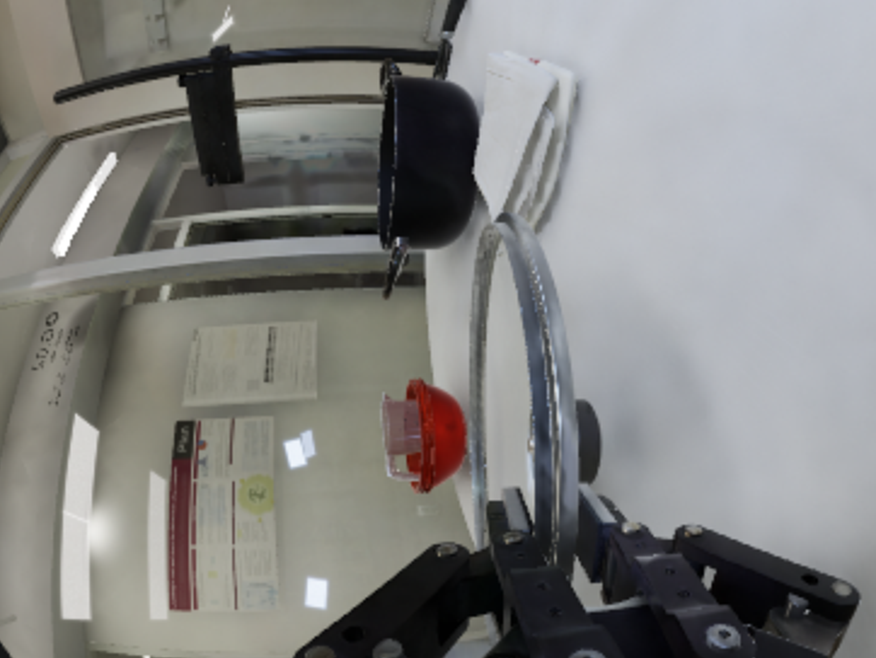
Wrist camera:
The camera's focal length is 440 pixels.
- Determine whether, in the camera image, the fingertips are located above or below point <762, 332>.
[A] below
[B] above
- [A] below
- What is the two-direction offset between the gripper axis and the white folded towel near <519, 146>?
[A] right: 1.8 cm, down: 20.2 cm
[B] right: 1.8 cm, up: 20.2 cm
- [B] right: 1.8 cm, up: 20.2 cm
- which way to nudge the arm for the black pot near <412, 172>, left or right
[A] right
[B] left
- [B] left
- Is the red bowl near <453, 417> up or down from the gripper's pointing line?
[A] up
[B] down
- [B] down
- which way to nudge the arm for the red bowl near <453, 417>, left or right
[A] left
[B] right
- [A] left
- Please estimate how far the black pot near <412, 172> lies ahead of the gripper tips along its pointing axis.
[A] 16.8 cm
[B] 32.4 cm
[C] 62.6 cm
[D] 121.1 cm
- [B] 32.4 cm
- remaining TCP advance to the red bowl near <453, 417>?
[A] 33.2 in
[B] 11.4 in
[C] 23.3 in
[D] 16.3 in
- [D] 16.3 in
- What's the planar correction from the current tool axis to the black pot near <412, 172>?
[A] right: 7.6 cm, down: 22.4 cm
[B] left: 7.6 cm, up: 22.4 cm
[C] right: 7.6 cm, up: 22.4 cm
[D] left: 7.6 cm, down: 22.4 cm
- [B] left: 7.6 cm, up: 22.4 cm
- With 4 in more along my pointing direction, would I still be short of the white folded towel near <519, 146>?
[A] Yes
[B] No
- [A] Yes
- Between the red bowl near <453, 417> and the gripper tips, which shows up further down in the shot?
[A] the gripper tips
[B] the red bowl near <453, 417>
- [A] the gripper tips
